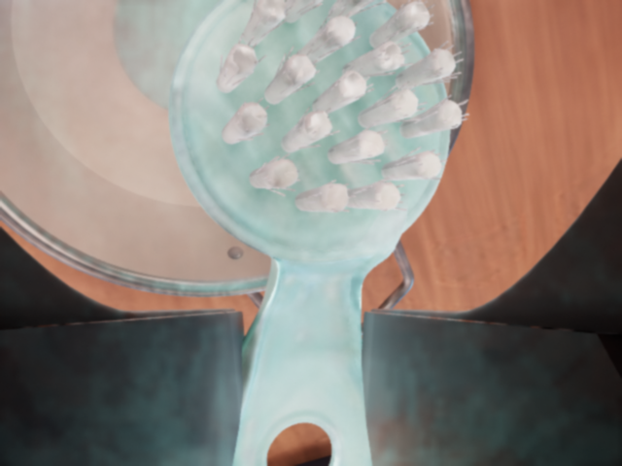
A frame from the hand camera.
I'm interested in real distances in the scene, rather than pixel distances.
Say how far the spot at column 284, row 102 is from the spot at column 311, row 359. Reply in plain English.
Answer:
Measured point to point, the spot at column 284, row 102 and the spot at column 311, row 359 are 5 cm apart.
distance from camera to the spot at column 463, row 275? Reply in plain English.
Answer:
Seen from the camera, the spot at column 463, row 275 lies at a depth of 21 cm.
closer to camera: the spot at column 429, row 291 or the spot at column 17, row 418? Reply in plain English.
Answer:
Comparing the spot at column 429, row 291 with the spot at column 17, row 418, the nearer to the camera is the spot at column 17, row 418.
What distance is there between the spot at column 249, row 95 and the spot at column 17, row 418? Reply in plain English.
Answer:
A straight line from the spot at column 249, row 95 to the spot at column 17, row 418 would be 7 cm long.
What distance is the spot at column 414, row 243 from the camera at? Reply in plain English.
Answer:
By my estimate, the spot at column 414, row 243 is 20 cm from the camera.
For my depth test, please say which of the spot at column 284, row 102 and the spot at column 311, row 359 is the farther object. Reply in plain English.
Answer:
Of the spot at column 284, row 102 and the spot at column 311, row 359, the one farther from the camera is the spot at column 311, row 359.
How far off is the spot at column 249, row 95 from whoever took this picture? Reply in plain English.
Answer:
The spot at column 249, row 95 sits 10 cm from the camera.
